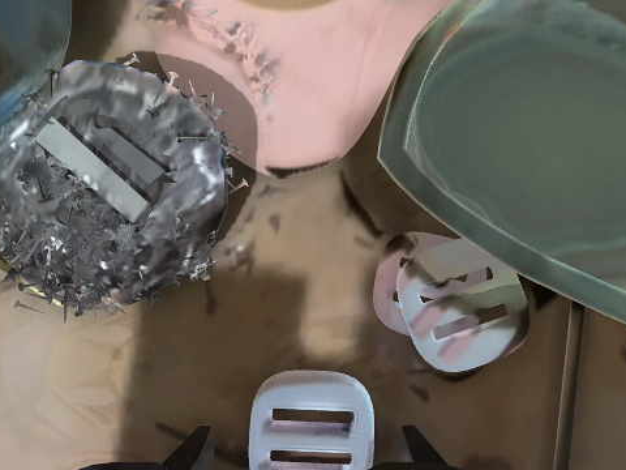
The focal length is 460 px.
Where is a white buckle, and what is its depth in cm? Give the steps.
Position in the image: (445, 357)
Edges: (442, 244), (485, 364)
Size in pixels = √((485 − 442)² + (364 − 244)²) = 127 px
Physical size ≈ 4.4 cm
Depth = focal length × physical size / size in pixels = 460 × 4.4 / 127 = 15.9 cm
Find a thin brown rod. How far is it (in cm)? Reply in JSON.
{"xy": [573, 362], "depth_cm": 16.4}
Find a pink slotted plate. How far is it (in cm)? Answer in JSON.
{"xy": [394, 251], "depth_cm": 17.2}
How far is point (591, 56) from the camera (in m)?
0.176
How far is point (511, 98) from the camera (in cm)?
17.5
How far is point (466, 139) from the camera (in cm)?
17.4
